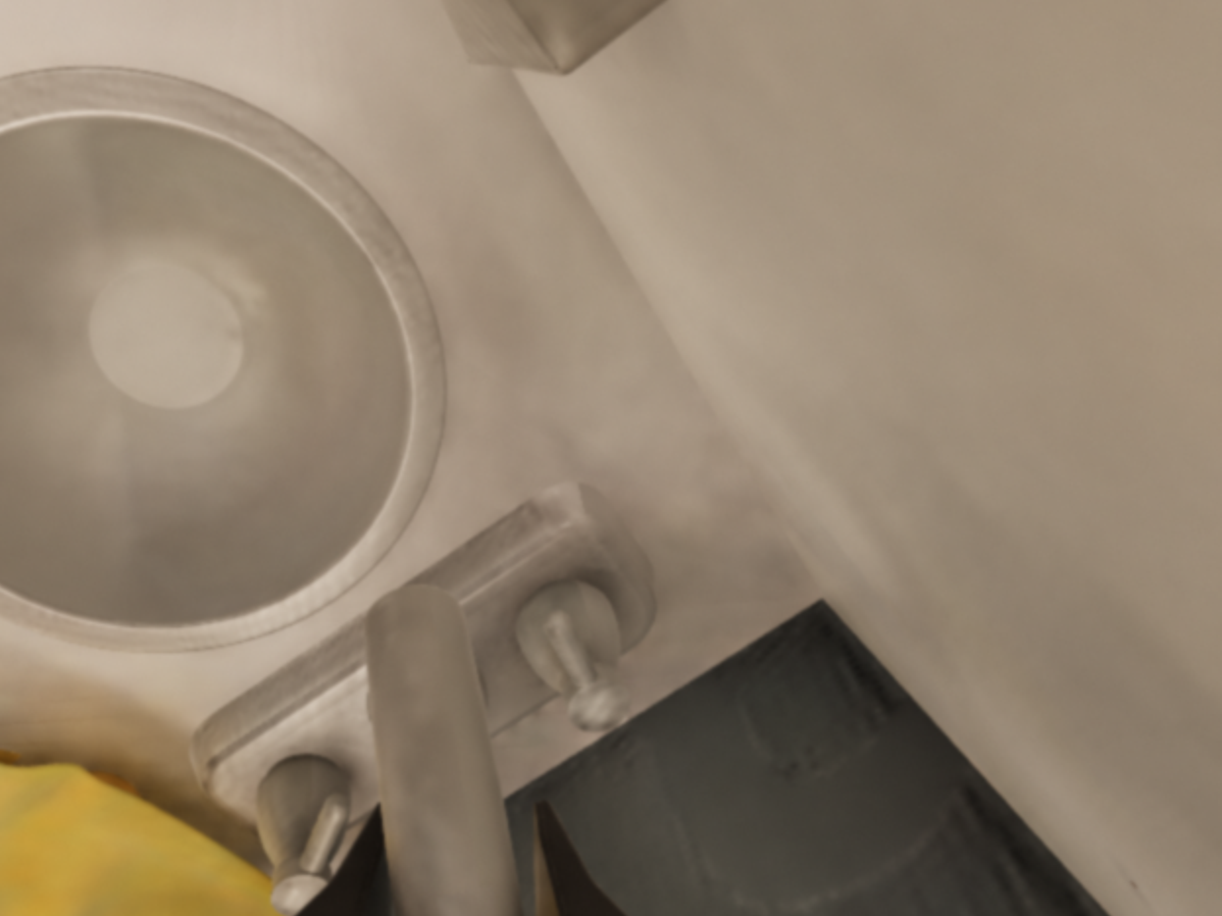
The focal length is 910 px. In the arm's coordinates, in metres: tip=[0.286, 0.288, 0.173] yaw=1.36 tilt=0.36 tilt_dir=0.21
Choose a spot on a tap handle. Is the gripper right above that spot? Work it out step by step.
Tap handle: pixel (554, 638)
Where the gripper would land: (409, 531)
Error right in the image ≈ 0.031 m
Error up in the image ≈ 0.000 m
Image right, in the arm's axes = (cos(yaw), sin(yaw)) = (cos(1.36), sin(1.36)) = (0.209, 0.978)
Image up, in the arm's axes = (-sin(yaw), cos(yaw)) = (-0.978, 0.209)
Move = error right * image right + error up * image up = 0.031 * (0.209, 0.978) + 0.000 * (-0.978, 0.209) = (0.006, 0.030) m
Goal = tip + move = (0.286, 0.288) + (0.006, 0.030) = (0.292, 0.318) m
Distance to move = sqrt(0.006^2 + 0.030^2) = 0.031 m
Lined up (within 0.02 m)? 0.031 >= 0.02, so no
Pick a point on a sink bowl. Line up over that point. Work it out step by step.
Sink bowl: pixel (55, 263)
Where the gripper would land: (409, 531)
Error right in the image ≈ -0.099 m
Error up in the image ≈ 0.072 m
Image right, in the arm's axes = (cos(yaw), sin(yaw)) = (cos(1.36), sin(1.36)) = (0.209, 0.978)
Image up, in the arm's axes = (-sin(yaw), cos(yaw)) = (-0.978, 0.209)
Move = error right * image right + error up * image up = -0.099 * (0.209, 0.978) + 0.072 * (-0.978, 0.209) = (-0.091, -0.082) m
Goal = tip + move = (0.286, 0.288) + (-0.091, -0.082) = (0.195, 0.206) m
Distance to move = sqrt((-0.091)^2 + (-0.082)^2) = 0.122 m
Lined up before the move (within 0.02 m)? 0.122 >= 0.02, so no
